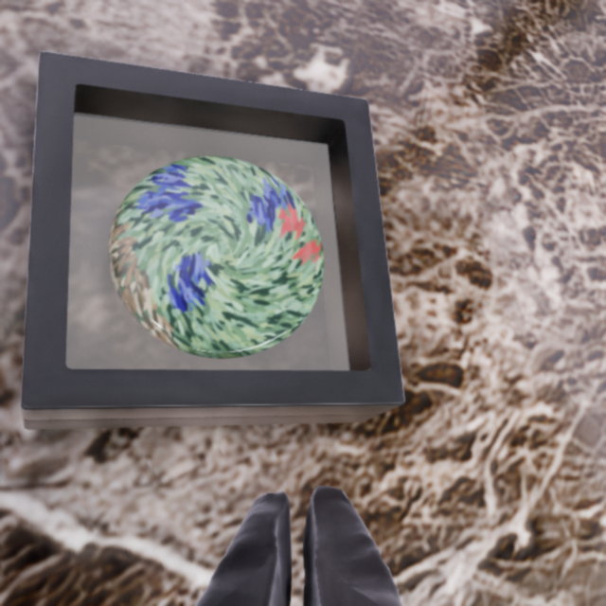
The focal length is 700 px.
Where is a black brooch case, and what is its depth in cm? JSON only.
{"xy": [323, 155], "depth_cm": 16.0}
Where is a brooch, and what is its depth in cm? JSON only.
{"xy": [207, 240], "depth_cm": 13.9}
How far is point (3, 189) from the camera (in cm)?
14.4
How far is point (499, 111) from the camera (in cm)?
19.9
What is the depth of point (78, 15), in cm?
16.3
